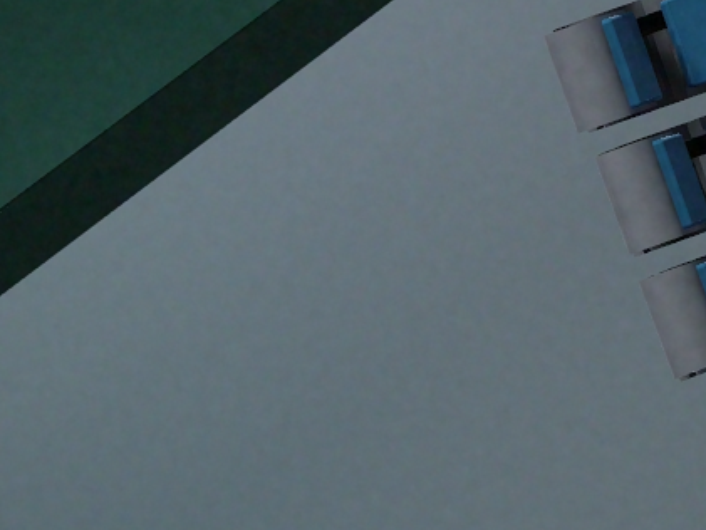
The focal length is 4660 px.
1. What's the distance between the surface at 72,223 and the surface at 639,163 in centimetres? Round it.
13 cm.
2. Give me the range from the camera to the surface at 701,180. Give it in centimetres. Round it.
112 cm.
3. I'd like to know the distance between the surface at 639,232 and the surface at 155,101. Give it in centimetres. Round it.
12 cm.
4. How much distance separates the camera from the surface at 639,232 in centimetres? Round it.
108 cm.
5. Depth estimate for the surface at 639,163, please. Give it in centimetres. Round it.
108 cm.
